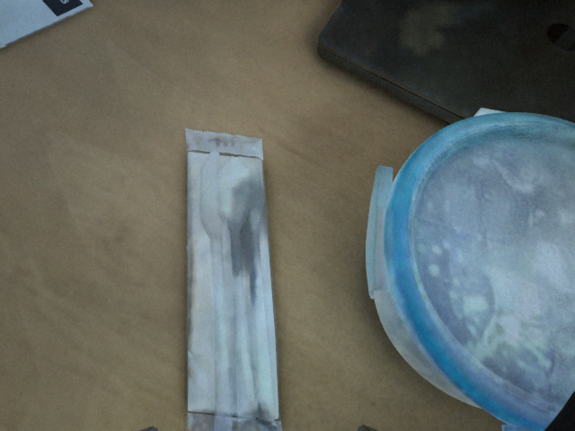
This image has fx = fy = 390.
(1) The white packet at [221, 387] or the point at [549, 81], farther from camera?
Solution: point at [549, 81]
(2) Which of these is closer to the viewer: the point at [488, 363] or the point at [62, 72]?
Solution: point at [488, 363]
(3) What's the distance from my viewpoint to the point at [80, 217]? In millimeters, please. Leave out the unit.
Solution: 246
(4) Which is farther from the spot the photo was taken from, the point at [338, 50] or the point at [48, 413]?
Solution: point at [338, 50]
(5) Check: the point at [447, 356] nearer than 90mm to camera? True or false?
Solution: False.
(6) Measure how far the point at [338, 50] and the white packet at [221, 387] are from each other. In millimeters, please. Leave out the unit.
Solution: 247
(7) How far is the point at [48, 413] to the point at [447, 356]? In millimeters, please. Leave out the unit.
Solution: 201
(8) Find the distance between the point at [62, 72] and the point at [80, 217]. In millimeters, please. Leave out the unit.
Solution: 117
